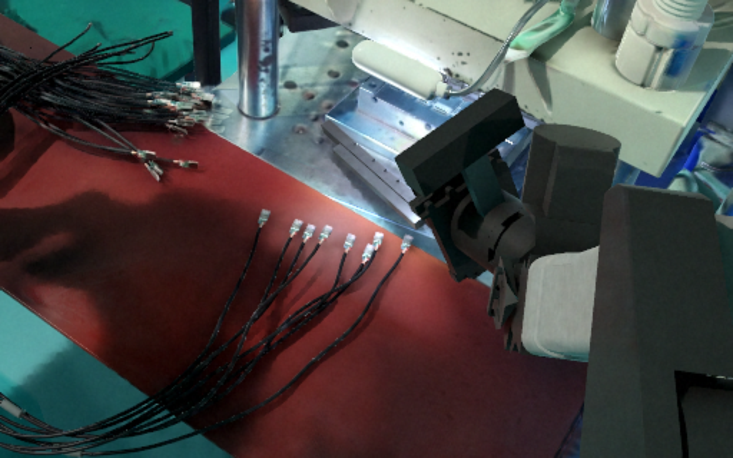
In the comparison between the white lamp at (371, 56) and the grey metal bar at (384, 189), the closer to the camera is the white lamp.
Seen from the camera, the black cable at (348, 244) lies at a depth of 30.0 in.
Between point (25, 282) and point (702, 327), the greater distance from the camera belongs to point (25, 282).
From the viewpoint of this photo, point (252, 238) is 30.0 in away.
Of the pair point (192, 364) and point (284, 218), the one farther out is point (284, 218).
